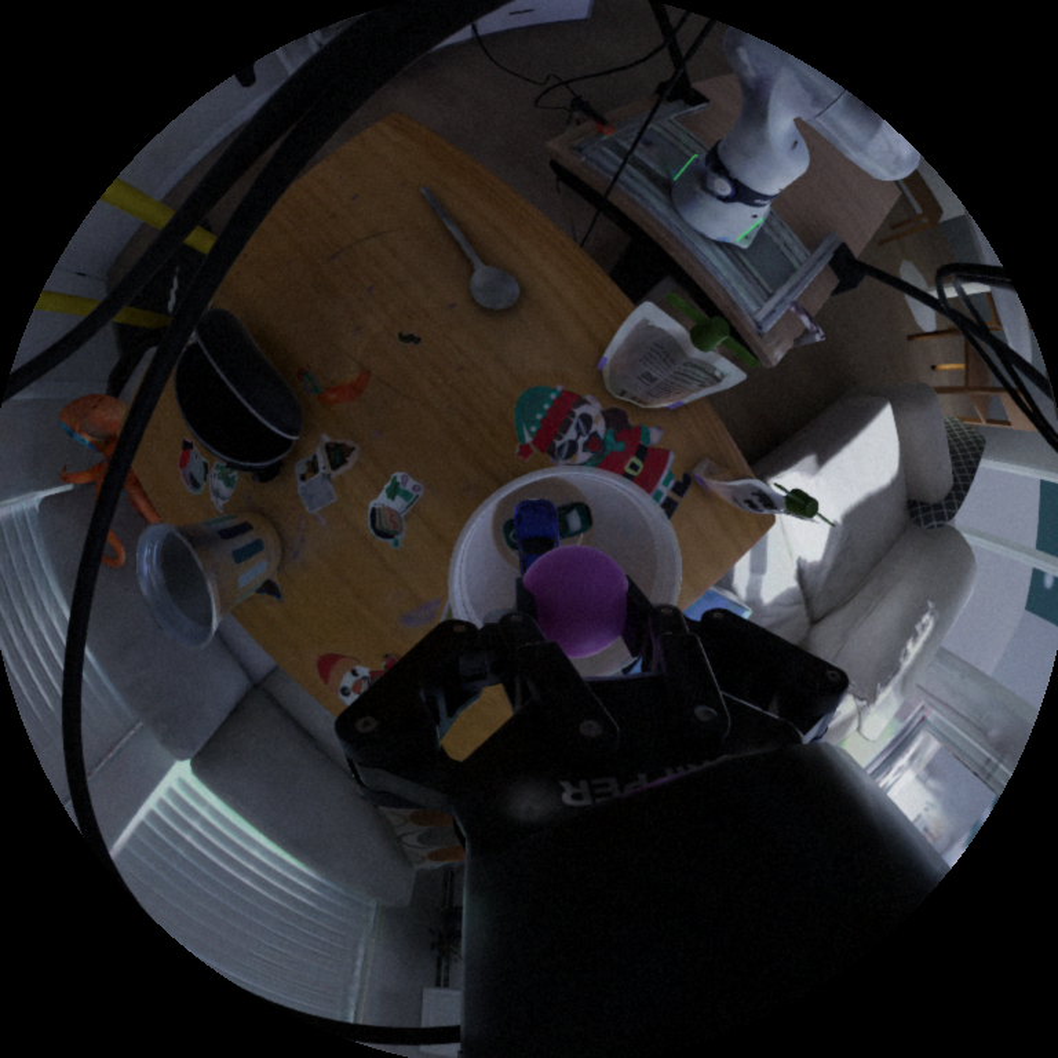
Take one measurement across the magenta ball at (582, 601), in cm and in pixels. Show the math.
Real span ≈ 4.5 cm
Endpoints: (563, 546), (599, 651)
Apparent span = √((599 − 563)² + (651 − 546)²) = 111 px
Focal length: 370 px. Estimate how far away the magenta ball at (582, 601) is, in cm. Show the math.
Depth = focal length × real span / apparent span = 370 × 4.5 / 111 = 15.0 cm
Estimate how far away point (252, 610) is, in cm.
31.3
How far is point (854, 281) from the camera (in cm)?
45.4
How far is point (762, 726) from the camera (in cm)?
6.7
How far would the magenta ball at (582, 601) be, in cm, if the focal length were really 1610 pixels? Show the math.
Depth = focal length × real span / apparent span = 1610 × 4.5 / 111 = 65.3 cm
